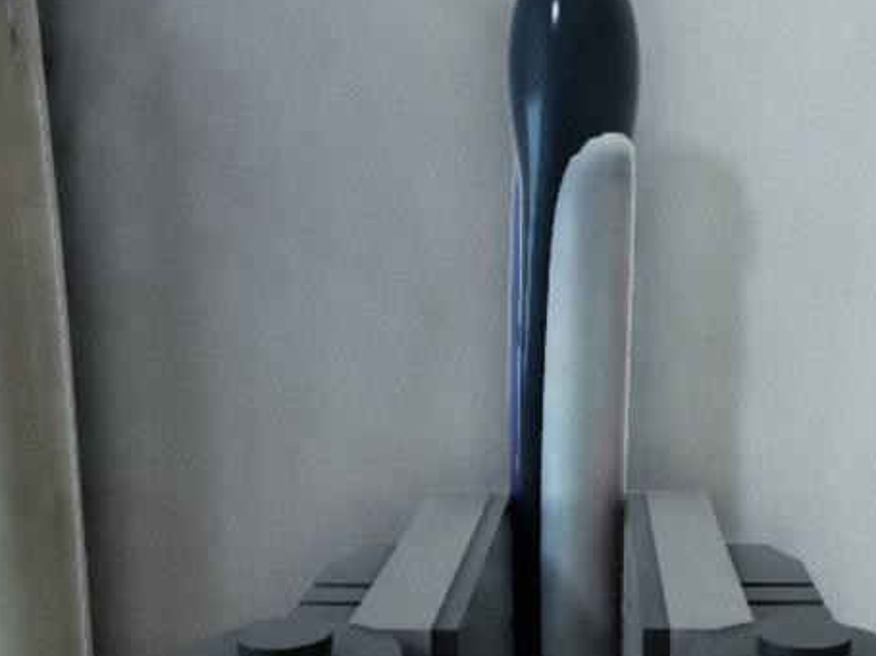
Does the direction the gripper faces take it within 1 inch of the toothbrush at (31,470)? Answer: nope
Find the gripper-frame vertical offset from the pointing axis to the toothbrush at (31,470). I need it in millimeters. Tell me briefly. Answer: Shift 10 millimeters up.
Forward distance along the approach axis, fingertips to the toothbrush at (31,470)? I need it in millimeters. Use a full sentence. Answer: In the gripper's forward direction, the gap from the tips to the toothbrush at (31,470) measures 15 millimeters.
